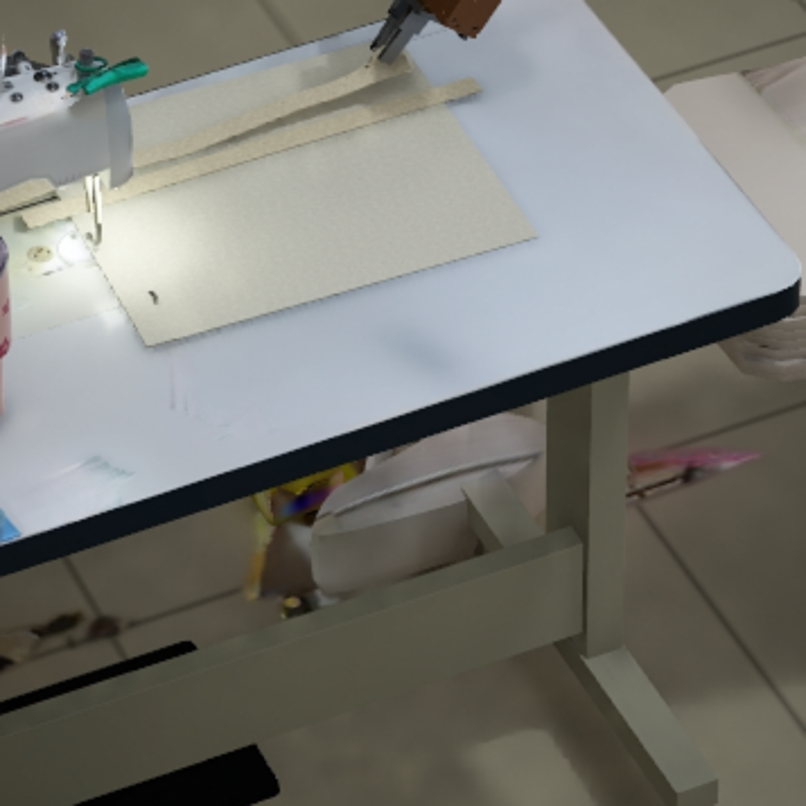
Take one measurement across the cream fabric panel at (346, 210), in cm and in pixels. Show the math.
Real size ≈ 39.4 cm
Edges: (107, 279), (491, 170)
Size in the image = sqrt((491 - 107)^2 + (279 - 170)^2) = 399 px
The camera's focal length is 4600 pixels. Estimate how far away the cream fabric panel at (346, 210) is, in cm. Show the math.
Depth = focal length * real size / size in the image = 4600 * 39.4 / 399 = 454.2 cm
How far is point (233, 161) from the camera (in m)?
4.426
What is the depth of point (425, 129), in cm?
446.0
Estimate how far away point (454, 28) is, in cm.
439.4
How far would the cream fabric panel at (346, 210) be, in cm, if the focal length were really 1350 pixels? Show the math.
Depth = focal length * real size / size in the image = 1350 * 39.4 / 399 = 133.3 cm
